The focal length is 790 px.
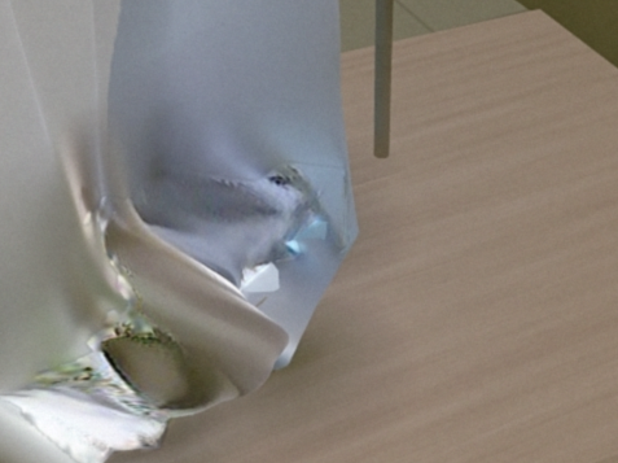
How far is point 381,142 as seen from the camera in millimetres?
1091

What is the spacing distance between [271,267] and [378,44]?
13.08 inches

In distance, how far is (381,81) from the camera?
103.4cm

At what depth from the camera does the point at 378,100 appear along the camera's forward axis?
1.053 meters

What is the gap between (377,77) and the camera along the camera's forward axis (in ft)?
3.390

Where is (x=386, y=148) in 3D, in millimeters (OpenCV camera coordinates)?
(107, -114, 1100)

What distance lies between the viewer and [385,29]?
0.989m

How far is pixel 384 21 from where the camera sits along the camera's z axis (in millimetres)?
983

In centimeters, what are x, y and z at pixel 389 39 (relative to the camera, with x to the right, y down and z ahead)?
(10.0, -24.0, 100.0)

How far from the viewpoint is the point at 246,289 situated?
0.855 meters

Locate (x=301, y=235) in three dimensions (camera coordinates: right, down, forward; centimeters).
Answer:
(-0.9, 0.5, 89.9)

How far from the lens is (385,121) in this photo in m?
1.072

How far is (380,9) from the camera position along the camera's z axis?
975mm

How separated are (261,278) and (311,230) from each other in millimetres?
89
